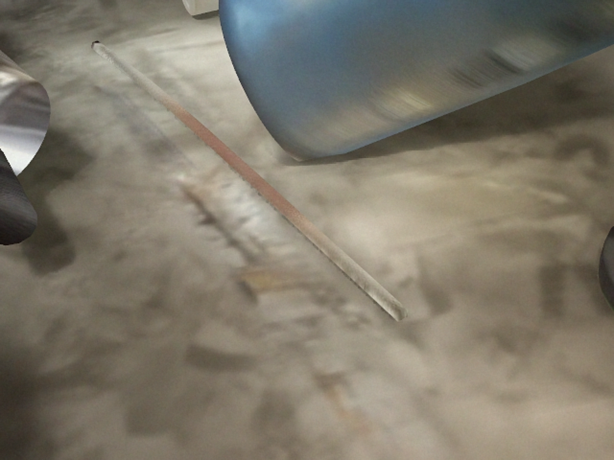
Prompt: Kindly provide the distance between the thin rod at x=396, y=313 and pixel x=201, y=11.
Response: That's roughly 219 mm.

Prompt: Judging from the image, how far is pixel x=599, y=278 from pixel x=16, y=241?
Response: They're about 178 mm apart.

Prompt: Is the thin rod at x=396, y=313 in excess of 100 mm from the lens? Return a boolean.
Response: true

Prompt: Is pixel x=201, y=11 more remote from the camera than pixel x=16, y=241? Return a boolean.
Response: true

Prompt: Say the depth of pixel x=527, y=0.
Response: Around 234 mm.

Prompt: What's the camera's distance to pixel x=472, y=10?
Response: About 237 mm from the camera.

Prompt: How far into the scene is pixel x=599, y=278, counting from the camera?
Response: Looks like 240 mm.

